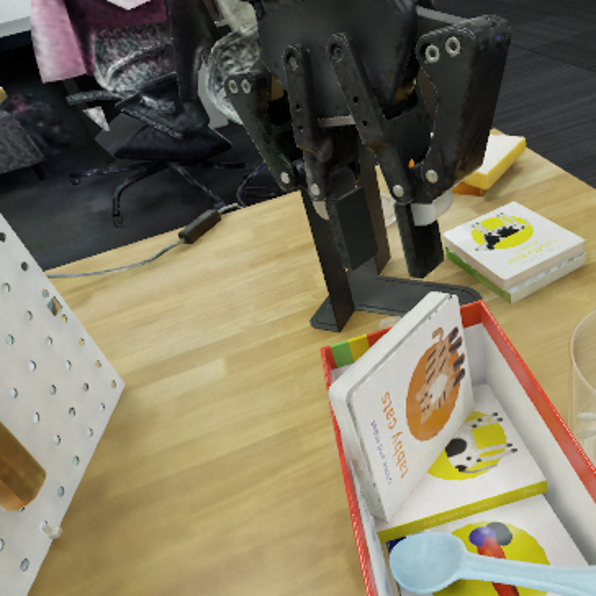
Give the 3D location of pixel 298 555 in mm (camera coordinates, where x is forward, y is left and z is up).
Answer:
(326, -3, -155)

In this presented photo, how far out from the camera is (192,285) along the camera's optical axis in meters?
0.604

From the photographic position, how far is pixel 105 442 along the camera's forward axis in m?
0.451

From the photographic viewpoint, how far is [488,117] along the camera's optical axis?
0.189m

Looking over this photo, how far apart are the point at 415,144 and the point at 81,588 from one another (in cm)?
33.6

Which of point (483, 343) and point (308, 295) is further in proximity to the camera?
point (308, 295)

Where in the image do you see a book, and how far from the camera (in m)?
[506, 256], 0.449 m

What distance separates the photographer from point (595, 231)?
0.480m

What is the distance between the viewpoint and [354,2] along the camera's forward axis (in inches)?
7.35

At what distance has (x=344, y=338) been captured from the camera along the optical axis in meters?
0.465

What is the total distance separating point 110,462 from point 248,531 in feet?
0.458

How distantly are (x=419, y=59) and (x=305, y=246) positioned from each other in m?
0.431

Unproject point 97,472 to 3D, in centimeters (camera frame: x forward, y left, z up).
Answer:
(42.9, 14.7, -13.1)

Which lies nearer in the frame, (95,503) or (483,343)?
(483,343)

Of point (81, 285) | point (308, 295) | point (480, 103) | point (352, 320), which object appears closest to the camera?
point (480, 103)

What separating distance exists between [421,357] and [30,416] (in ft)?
0.899

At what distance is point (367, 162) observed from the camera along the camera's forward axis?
463 mm

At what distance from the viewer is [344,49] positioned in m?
0.192
